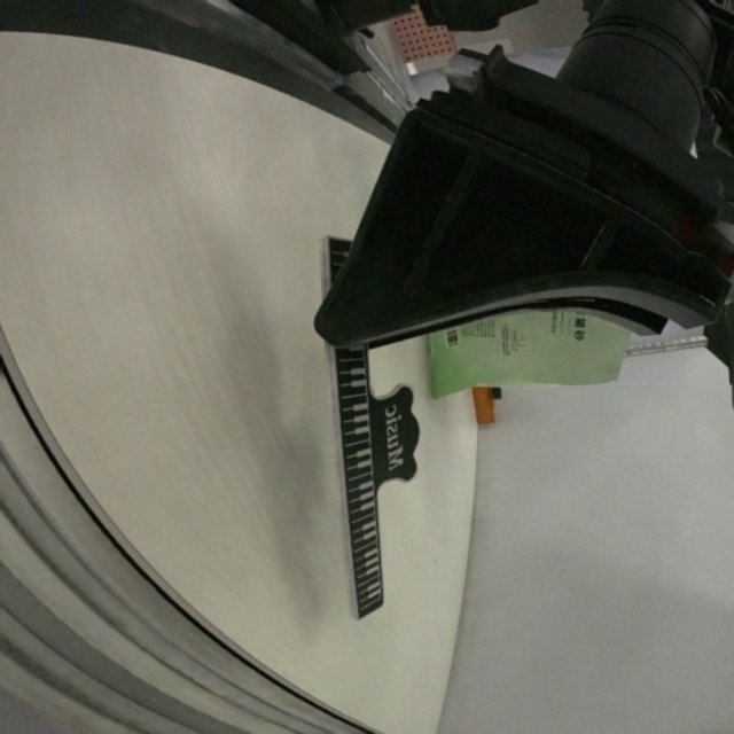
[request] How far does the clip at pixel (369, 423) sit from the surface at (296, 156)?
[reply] 0.151 m
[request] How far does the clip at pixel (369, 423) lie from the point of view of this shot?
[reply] 0.132 m
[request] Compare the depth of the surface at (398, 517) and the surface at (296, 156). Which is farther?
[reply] the surface at (398, 517)
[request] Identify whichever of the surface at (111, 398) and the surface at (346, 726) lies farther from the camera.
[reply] the surface at (346, 726)
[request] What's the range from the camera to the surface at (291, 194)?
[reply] 0.167 m
